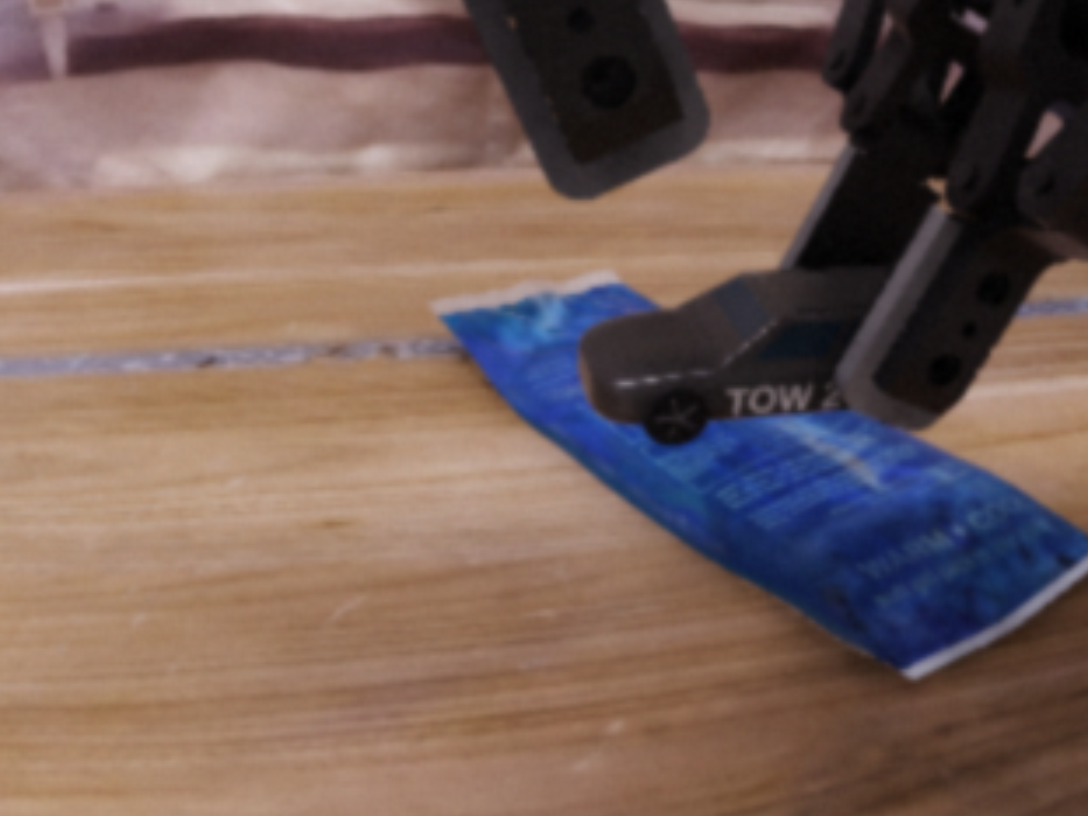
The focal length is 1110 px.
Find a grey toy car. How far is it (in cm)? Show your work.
Position in the image: (641, 376)
Endpoints: (584, 385), (852, 327)
Apparent size = sqrt((852 - 584)**2 + (385 - 327)**2) = 274 px
True size ~ 4.8 cm
Distance from the camera = focal length * true size / apparent size = 1110 * 4.8 / 274 = 19.4 cm
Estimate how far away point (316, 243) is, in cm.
61.6
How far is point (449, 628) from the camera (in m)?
0.33
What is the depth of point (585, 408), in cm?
42.8
